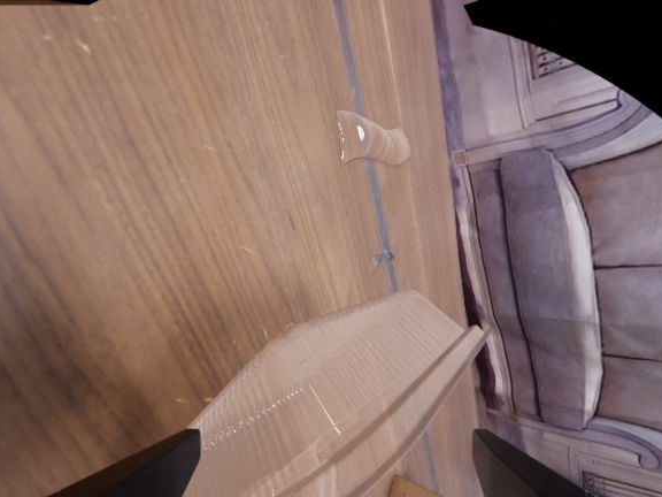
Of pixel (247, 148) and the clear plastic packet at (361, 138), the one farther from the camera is the clear plastic packet at (361, 138).
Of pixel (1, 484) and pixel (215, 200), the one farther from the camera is pixel (215, 200).
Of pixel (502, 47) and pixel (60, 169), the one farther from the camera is pixel (502, 47).
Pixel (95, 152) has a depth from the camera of 16.0 cm.
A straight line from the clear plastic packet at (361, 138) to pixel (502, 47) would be 32.0 cm long.
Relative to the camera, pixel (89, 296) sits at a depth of 15.9 cm.
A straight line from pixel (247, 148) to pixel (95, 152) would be 8.6 cm long.
